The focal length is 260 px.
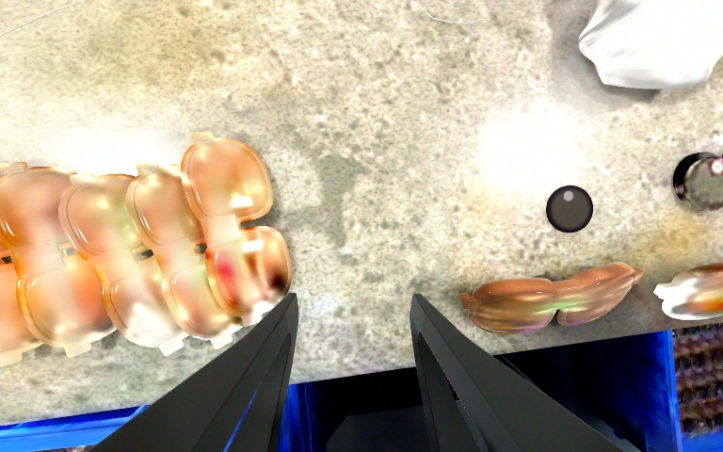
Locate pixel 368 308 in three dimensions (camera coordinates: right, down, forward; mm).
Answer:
(5, 59, 185)

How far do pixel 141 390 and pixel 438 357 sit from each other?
22.0 centimetres

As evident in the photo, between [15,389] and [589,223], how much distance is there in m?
0.420

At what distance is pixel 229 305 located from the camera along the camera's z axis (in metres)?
0.160

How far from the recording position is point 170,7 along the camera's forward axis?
17.5 cm

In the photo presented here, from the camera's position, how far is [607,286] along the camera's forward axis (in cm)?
16.5

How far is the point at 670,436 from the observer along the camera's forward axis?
694 millimetres

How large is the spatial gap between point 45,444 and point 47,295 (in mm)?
162

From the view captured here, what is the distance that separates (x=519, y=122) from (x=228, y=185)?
0.660 feet

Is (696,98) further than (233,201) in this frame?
Yes

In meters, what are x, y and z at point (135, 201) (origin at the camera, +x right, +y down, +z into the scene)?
(-0.135, -0.015, 0.155)

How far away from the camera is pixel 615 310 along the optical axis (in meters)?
0.191

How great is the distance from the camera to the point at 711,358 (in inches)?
28.53

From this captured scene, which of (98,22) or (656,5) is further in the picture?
(98,22)

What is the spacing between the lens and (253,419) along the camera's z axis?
81mm

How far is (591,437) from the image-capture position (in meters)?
0.045
